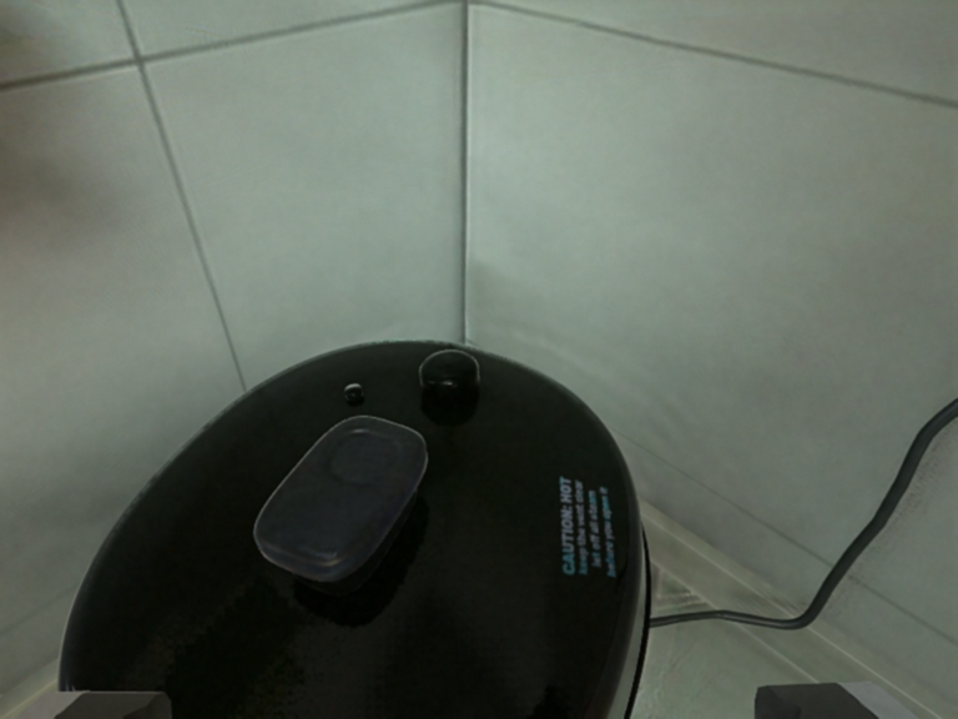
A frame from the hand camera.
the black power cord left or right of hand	right
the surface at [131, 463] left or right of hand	left
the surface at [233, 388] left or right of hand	left
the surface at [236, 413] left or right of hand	left
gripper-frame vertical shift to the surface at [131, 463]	0.8 inches down
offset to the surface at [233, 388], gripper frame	6.5 inches left / 1.0 inches up / 13.9 inches forward
